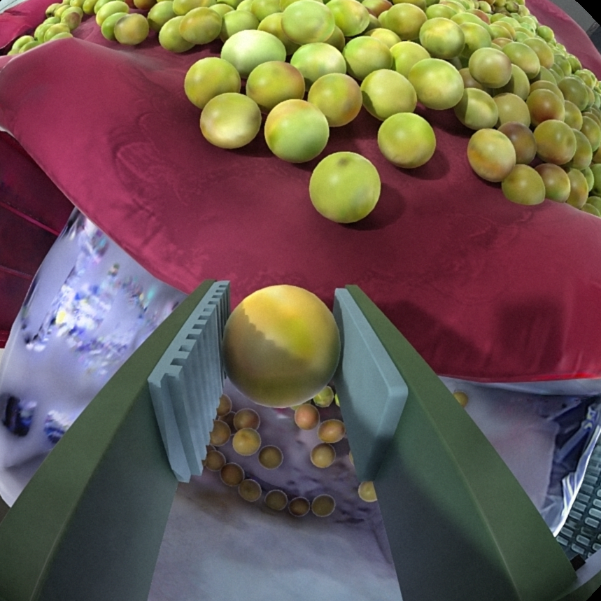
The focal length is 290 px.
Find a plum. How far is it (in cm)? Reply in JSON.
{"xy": [287, 322], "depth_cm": 6.0}
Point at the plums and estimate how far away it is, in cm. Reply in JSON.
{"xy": [248, 490], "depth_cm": 32.8}
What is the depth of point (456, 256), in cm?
11.7
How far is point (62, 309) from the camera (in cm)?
15.3
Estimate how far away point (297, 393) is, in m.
0.06
